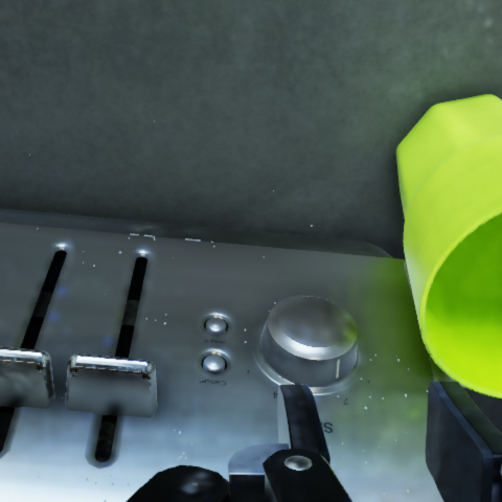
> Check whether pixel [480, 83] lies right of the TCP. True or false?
true
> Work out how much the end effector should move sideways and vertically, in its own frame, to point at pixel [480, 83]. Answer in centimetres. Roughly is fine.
right: 8 cm and up: 9 cm
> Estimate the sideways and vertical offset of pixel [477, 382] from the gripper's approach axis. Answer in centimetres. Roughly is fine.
right: 6 cm and down: 2 cm
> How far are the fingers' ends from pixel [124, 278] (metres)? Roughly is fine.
0.14 m
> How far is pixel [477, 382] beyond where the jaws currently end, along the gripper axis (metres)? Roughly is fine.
0.08 m
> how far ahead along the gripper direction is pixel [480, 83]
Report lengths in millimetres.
157 mm
